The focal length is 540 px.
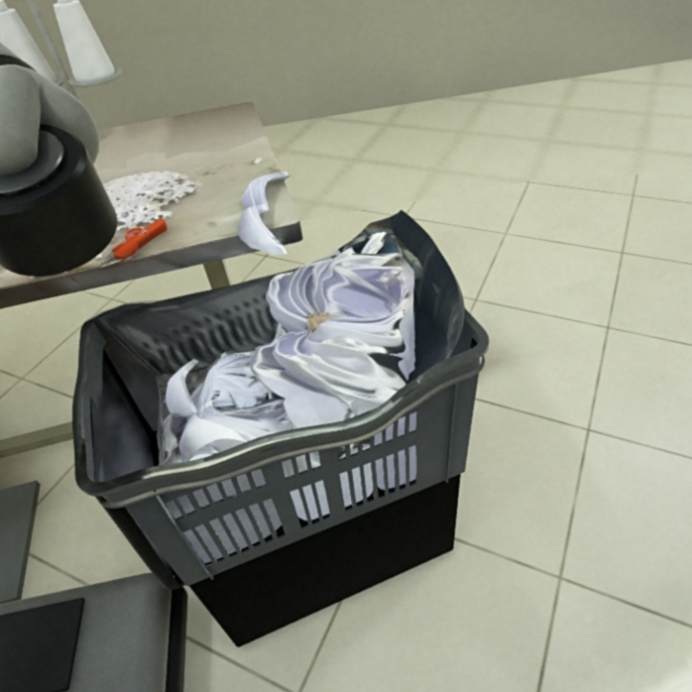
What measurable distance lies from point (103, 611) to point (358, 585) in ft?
1.566

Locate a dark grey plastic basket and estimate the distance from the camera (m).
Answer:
(444, 415), 0.777 m

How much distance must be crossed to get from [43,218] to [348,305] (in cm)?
52.9

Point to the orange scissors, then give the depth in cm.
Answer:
[130,244], 80.6 cm

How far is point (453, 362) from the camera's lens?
689 millimetres

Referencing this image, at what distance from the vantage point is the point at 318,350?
0.728 metres

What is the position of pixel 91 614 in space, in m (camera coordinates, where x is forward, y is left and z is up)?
(0.962, 0.453, -0.479)

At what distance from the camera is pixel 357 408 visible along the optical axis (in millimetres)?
729

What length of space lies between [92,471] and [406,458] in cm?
43.1

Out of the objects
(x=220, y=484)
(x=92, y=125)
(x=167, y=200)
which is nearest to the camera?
(x=92, y=125)

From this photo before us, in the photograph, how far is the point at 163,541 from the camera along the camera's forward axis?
72.7cm

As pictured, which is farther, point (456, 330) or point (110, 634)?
point (110, 634)

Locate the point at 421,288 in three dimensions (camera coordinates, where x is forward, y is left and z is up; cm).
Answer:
(83.5, -11.9, 8.9)

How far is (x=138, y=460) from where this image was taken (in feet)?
2.878

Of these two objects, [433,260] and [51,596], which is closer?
[433,260]

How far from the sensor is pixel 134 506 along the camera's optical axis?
658 millimetres

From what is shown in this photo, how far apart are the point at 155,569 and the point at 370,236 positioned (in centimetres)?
61.4

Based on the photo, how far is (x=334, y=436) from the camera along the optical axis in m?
0.698

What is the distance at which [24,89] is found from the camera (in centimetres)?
36.5
